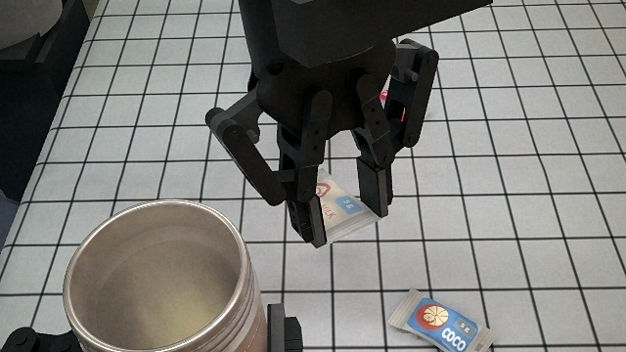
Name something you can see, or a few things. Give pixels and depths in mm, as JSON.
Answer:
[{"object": "blue candy packet", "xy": [467, 331], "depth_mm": 458}]

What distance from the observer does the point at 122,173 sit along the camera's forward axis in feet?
1.904

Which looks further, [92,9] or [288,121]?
[92,9]

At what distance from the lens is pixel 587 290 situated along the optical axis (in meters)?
0.484

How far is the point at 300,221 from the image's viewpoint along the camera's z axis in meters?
0.365

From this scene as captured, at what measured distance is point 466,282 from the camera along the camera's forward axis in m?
0.493

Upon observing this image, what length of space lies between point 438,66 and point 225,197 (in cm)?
27.2

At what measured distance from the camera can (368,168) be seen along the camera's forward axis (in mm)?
379

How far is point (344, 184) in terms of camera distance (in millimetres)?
561

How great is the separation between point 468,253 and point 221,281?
0.298 m

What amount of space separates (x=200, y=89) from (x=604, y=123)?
1.318 ft

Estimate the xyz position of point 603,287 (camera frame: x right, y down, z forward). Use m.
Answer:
(0.223, 0.086, 0.485)

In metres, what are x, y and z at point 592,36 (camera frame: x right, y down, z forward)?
(0.306, -0.153, 0.691)

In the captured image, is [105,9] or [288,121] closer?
[288,121]

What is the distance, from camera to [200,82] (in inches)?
26.09

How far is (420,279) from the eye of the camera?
0.496 metres

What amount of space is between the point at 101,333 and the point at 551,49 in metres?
0.595

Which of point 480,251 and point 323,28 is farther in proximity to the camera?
point 480,251
